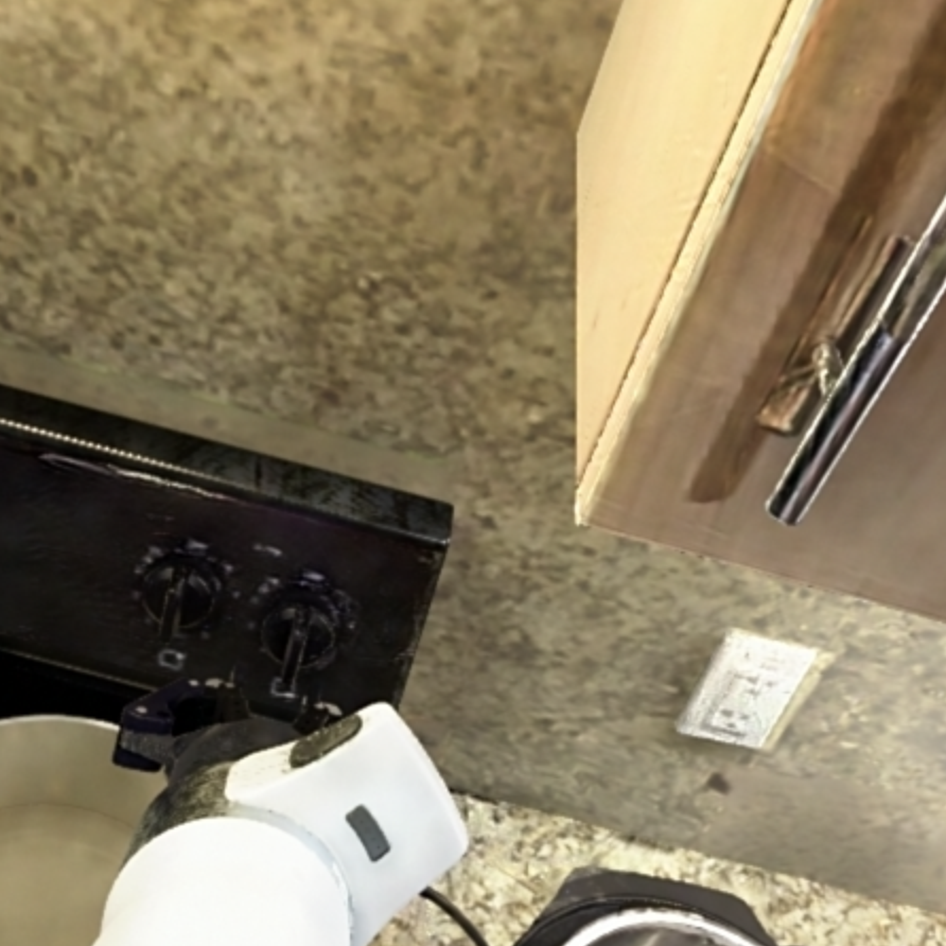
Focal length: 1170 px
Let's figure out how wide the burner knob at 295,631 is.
It measures about 42 millimeters.
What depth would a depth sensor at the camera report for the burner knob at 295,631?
680 millimeters or so.
